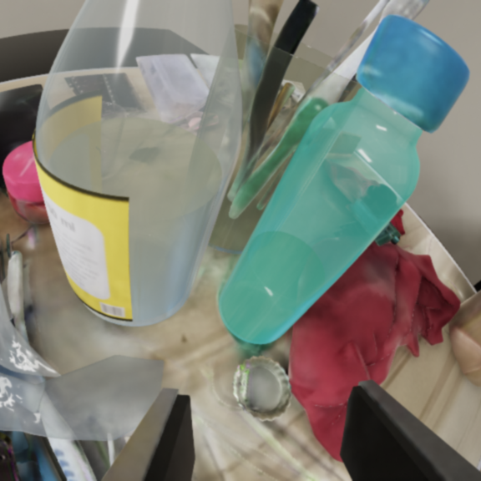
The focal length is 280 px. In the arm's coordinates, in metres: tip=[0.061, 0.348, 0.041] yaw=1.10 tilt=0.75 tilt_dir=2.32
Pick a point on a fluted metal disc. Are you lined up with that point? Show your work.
Fluted metal disc: pixel (256, 395)
Going straight down, the gripper lands at: (213, 432)
Offset right in the image ≈ 0.020 m
Offset up in the image ≈ 0.018 m
Image right, in the arm's axes = (cos(yaw), sin(yaw)) = (cos(1.10), sin(1.10)) = (0.454, 0.891)
Image up, in the arm's axes = (-sin(yaw), cos(yaw)) = (-0.891, 0.454)
Move = offset right · image right + offset up · image up = 0.020 · (0.454, 0.891) + 0.018 · (-0.891, 0.454) = (-0.007, 0.026) m
Target = tip + move = (0.061, 0.348) + (-0.007, 0.026) = (0.054, 0.374) m
Length of the move = √((-0.007)² + 0.026²) = 0.027 m
Lined up (within 0.02 m)? 0.027 ≥ 0.02, so no
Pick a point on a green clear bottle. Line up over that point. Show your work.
Green clear bottle: pixel (329, 197)
Going straight down, the gripper lands at: (213, 432)
Offset right in the image ≈ 0.007 m
Offset up in the image ≈ 0.054 m
Image right, in the arm's axes = (cos(yaw), sin(yaw)) = (cos(1.10), sin(1.10)) = (0.454, 0.891)
Image up, in the arm's axes = (-sin(yaw), cos(yaw)) = (-0.891, 0.454)
Move = offset right · image right + offset up · image up = 0.007 · (0.454, 0.891) + 0.054 · (-0.891, 0.454) = (-0.045, 0.031) m
Target = tip + move = (0.061, 0.348) + (-0.045, 0.031) = (0.016, 0.379) m
Length of the move = √((-0.045)² + 0.031²) = 0.055 m
Lined up before the move (within 0.02 m)? 0.055 ≥ 0.02, so no
